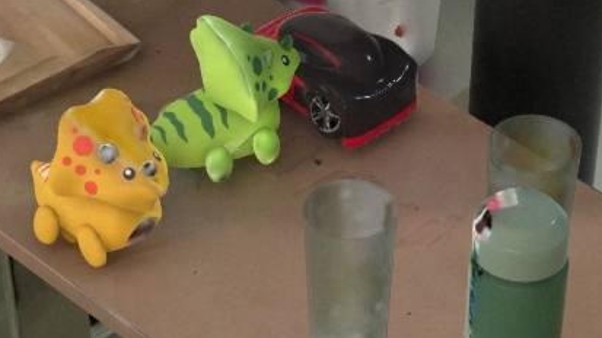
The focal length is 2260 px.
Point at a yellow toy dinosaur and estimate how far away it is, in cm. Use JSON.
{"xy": [77, 194], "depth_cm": 175.1}
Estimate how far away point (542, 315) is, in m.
1.575
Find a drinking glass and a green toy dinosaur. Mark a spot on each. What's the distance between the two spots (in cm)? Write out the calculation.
Drinking glass: pixel (337, 249), depth ≈ 163.3 cm
Green toy dinosaur: pixel (235, 61), depth ≈ 180.2 cm
Offset across the image ≈ 17.7 cm
Depth offset = 180.2 - 163.3 = 16.9 cm
Total distance = √(offset across the image² + depth offset²) = √(17.7² + 16.9²) = 24.5 cm
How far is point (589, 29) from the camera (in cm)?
206.6
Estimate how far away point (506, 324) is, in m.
1.578
